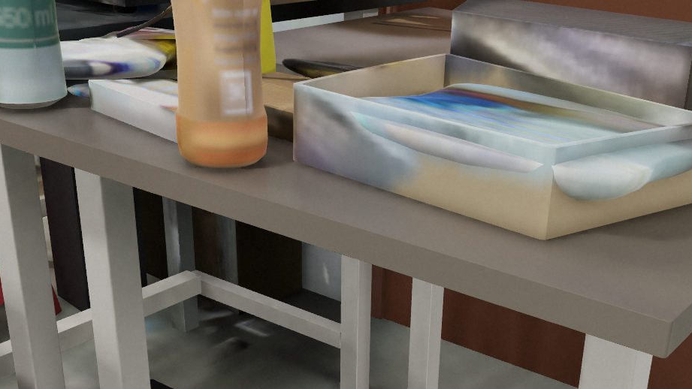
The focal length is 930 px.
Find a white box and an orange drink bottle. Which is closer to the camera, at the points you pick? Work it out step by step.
White box: pixel (135, 100), depth ≈ 74.6 cm
Orange drink bottle: pixel (228, 104), depth ≈ 65.2 cm
Comparison: 65.2 < 74.6
Closer: orange drink bottle
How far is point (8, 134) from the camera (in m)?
0.76
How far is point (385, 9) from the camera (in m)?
1.77
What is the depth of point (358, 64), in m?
1.04
